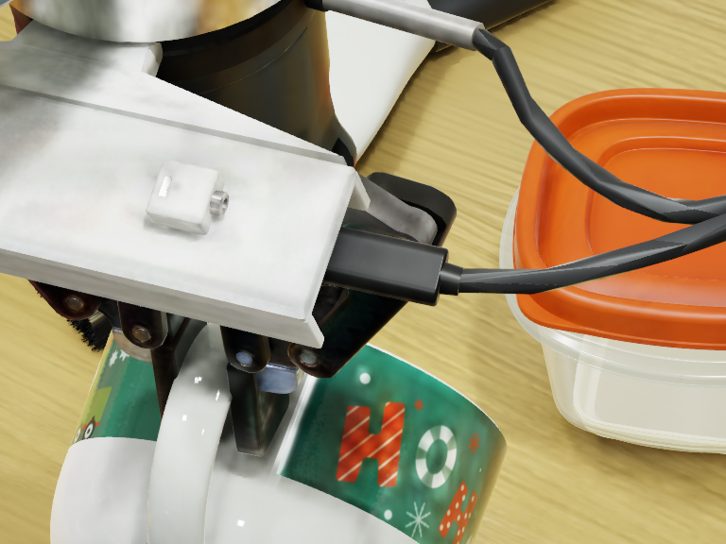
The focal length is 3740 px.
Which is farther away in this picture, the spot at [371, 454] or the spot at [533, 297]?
The spot at [533, 297].
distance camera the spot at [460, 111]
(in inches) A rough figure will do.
54 in.
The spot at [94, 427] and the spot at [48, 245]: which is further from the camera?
The spot at [94, 427].
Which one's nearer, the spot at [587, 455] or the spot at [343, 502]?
The spot at [343, 502].
